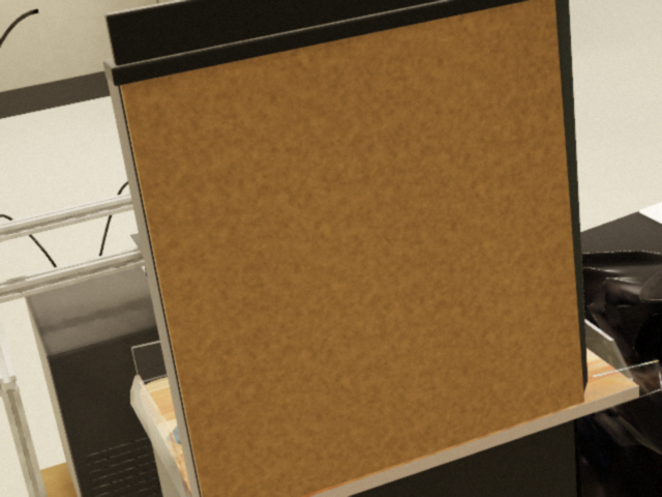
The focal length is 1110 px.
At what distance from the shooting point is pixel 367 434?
88.3 centimetres

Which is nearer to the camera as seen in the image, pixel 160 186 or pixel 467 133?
pixel 160 186

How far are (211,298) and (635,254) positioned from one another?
2.038ft

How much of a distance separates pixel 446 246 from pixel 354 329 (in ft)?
0.31

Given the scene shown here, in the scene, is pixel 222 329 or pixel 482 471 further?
pixel 482 471

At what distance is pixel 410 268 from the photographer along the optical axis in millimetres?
846

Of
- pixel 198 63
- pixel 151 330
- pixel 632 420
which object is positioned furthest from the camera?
pixel 151 330

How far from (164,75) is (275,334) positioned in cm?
21.4

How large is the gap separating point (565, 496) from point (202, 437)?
1.153 feet

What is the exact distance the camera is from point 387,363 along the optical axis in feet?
2.85

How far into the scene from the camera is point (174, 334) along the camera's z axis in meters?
0.79

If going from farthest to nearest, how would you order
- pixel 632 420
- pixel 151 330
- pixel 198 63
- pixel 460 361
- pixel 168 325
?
pixel 151 330
pixel 632 420
pixel 460 361
pixel 168 325
pixel 198 63

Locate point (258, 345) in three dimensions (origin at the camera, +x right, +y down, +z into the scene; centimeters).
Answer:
(-5.4, 7.2, 82.0)

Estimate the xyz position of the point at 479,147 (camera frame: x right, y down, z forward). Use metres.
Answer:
(0.112, -0.076, 0.833)

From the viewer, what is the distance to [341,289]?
0.83 metres

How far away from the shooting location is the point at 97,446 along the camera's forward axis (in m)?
1.37

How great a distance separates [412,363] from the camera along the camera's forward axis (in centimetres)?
87.6

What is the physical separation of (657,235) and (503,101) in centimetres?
62.2

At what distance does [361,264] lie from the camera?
0.83 meters

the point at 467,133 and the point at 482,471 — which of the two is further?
the point at 482,471

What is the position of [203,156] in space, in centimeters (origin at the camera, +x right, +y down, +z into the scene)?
(-8.7, -6.2, 75.6)

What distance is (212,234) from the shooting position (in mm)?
777

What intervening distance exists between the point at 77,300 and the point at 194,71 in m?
0.77
